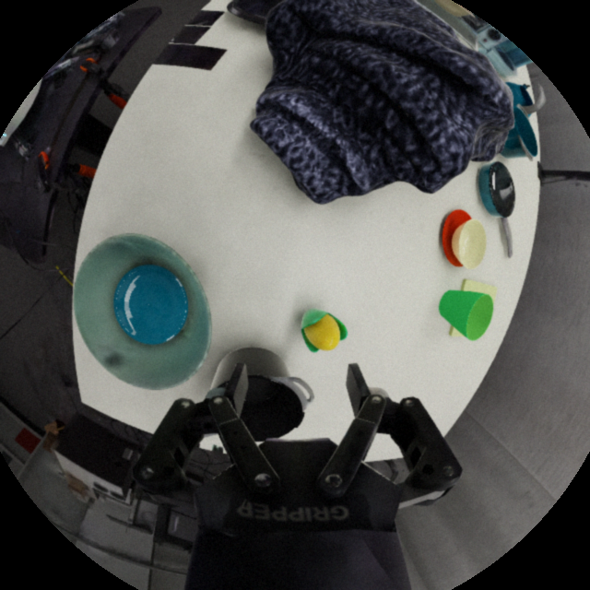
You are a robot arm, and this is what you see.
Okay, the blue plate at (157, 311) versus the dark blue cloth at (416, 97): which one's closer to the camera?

The dark blue cloth

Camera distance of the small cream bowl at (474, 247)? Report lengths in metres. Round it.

Approximately 0.31 m

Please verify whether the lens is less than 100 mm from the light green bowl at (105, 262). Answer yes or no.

No

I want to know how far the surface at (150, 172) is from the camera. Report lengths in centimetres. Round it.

Approximately 22 cm

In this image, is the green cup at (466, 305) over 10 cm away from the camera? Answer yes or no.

Yes

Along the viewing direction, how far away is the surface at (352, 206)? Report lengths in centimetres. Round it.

Approximately 28 cm

